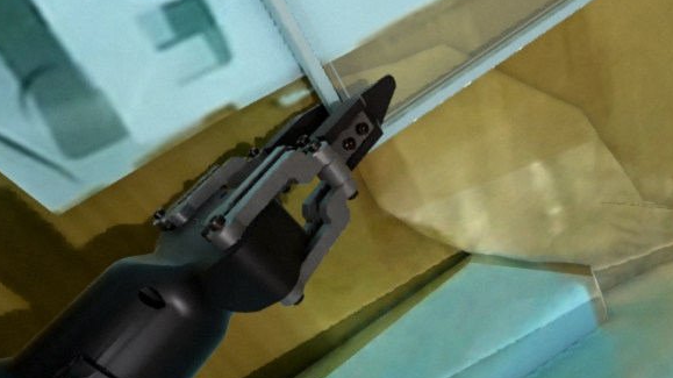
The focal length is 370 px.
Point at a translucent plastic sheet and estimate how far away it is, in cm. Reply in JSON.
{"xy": [463, 154], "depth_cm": 27.3}
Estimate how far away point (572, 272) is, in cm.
32.5
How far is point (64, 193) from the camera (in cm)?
19.4
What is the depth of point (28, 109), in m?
0.179
